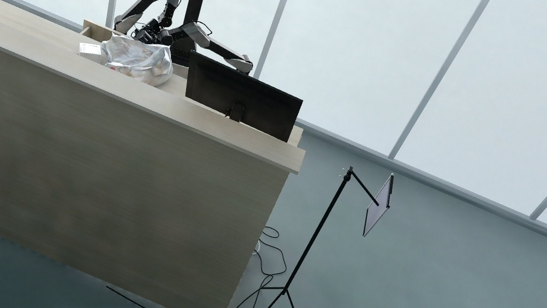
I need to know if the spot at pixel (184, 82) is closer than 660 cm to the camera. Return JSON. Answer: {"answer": true}
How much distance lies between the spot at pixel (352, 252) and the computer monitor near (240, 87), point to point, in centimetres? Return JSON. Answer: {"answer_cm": 178}
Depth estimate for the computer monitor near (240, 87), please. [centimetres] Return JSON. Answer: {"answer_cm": 239}
